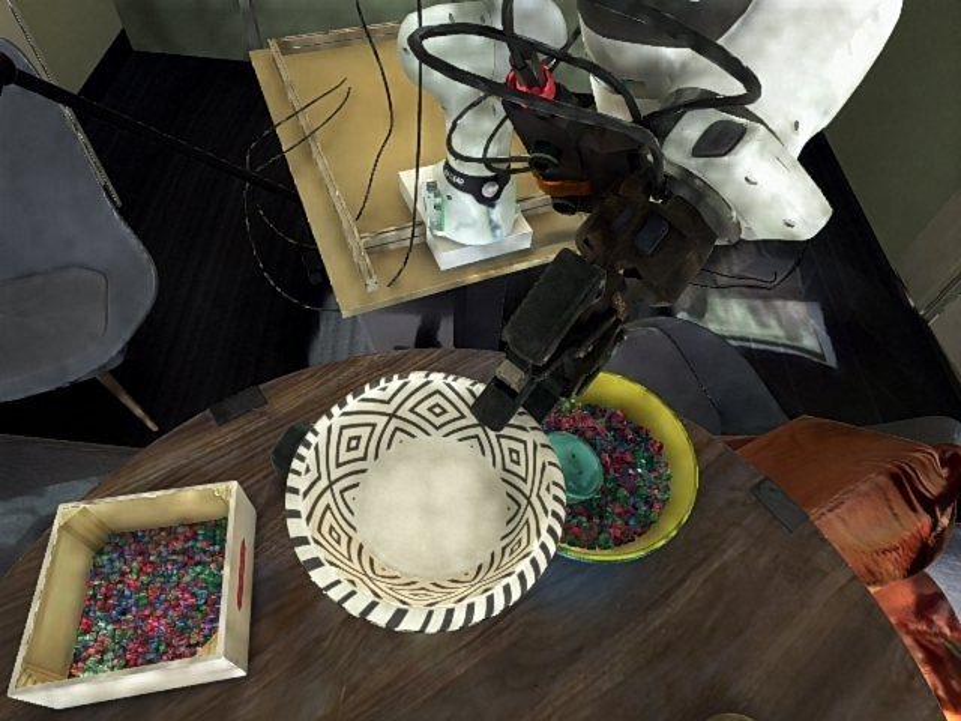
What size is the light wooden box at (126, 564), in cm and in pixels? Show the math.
Physical size ≈ 14.4 cm
Edges: (117, 495), (144, 693)
Apparent size = √((144 − 117)² + (693 − 495)²) = 200 px
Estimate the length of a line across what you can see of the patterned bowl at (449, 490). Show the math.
Physical size ≈ 14.7 cm
Edges: (309, 431), (540, 575)
Apparent size = √((540 − 309)² + (575 − 431)²) = 272 px
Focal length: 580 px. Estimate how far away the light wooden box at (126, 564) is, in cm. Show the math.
Depth = focal length × physical size / apparent size = 580 × 14.4 / 200 = 41.8 cm
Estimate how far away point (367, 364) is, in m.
0.62
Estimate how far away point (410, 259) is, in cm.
113.4
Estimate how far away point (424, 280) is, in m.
1.10
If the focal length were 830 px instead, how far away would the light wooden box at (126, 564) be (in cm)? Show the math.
Depth = focal length × physical size / apparent size = 830 × 14.4 / 200 = 59.8 cm
